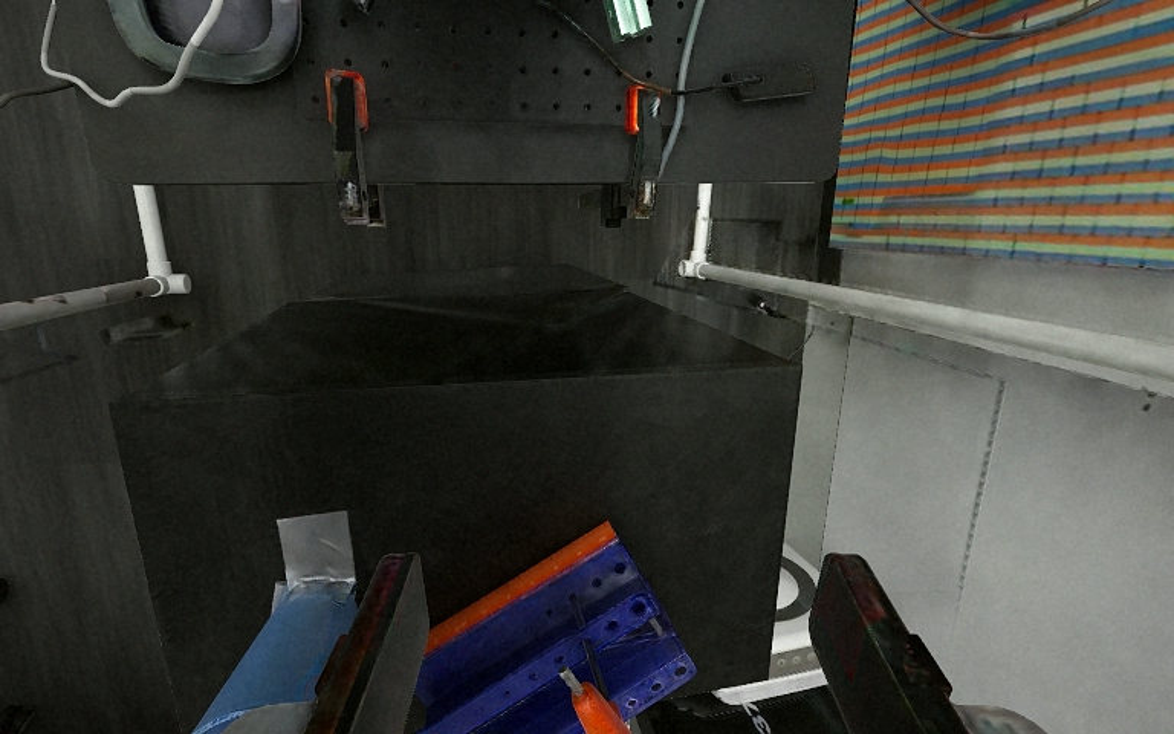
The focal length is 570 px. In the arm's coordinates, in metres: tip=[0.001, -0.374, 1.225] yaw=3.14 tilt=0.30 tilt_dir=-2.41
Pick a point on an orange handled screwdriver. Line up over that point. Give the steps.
Orange handled screwdriver: pixel (589, 705)
Going straight down, the gripper lands at: (465, 244)
Offset right in the image ≈ 0.025 m
Offset up in the image ≈ -0.178 m
Image right, in the arm's axes = (cos(yaw), sin(yaw)) = (cos(3.14), sin(3.14)) = (-1.000, 0.002)
Image up, in the arm's axes = (-sin(yaw), cos(yaw)) = (-0.002, -1.000)
Move = offset right × image right + offset up × image up = 0.025 × (-1.000, 0.002) + (-0.178) × (-0.002, -1.000) = (-0.025, 0.178) m
New position = tip + move = (0.001, -0.374) + (-0.025, 0.178) = (-0.024, -0.196) m
Length of the move = √((-0.025)² + 0.178²) = 0.180 m
Lined up to begin with (within 0.02 m)? 0.180 ≥ 0.02, so no
